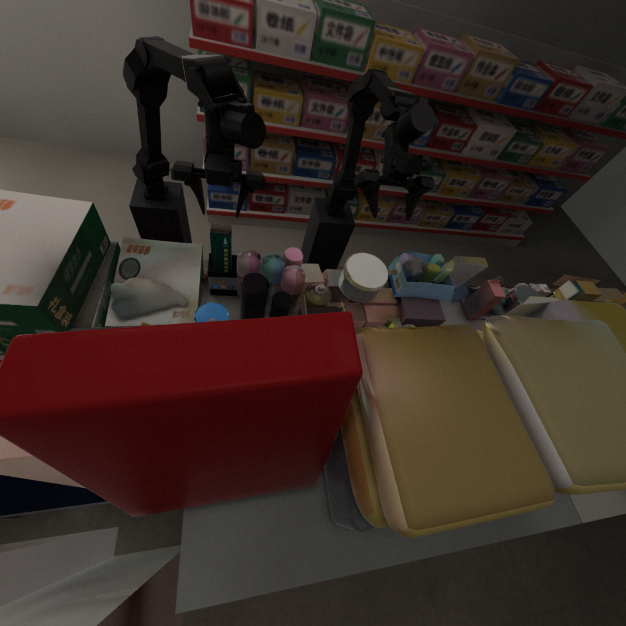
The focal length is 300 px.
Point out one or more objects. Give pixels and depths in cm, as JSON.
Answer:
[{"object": "yellow package", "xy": [445, 475], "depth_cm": 37.4}, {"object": "black cylinder", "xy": [280, 301], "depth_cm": 66.6}, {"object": "reddish carton", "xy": [495, 292], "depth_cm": 86.8}, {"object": "large red gift bag", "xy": [211, 418], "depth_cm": 38.0}, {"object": "round tub", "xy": [353, 296], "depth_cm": 80.5}, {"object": "dark cylindrical tumbler", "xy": [256, 294], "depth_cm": 63.4}]

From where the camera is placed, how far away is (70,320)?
2.056ft

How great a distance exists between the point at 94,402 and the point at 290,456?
30.8 centimetres

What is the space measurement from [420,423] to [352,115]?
89.0 centimetres

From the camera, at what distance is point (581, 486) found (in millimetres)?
398

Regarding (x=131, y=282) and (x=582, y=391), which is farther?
(x=131, y=282)

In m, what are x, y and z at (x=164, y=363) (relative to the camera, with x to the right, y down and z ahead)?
(-0.177, 0.060, 0.353)

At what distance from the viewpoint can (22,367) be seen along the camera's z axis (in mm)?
323

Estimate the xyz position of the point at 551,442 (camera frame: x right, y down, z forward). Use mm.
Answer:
(340, 185, 424)

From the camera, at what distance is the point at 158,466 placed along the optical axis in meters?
0.431

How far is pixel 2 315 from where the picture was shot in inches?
21.07

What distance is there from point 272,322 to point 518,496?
38.9cm

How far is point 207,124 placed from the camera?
563mm

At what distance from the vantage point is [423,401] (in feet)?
1.394

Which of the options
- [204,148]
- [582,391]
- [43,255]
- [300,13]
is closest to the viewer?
[582,391]

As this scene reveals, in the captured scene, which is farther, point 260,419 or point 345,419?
point 345,419

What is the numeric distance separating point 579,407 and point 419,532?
12.84 inches

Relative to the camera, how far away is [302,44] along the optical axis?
179.4 centimetres
